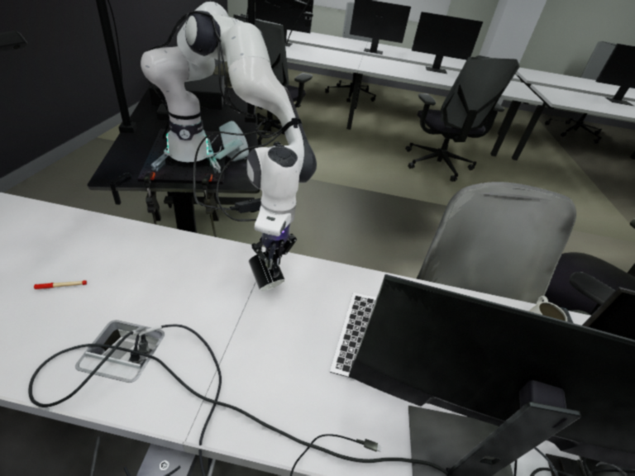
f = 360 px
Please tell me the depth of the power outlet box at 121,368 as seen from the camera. ~89.2 cm
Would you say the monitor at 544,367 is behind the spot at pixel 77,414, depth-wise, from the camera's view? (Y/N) N
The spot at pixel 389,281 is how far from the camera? ~57.6 cm
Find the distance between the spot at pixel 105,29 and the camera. ~137.1 cm
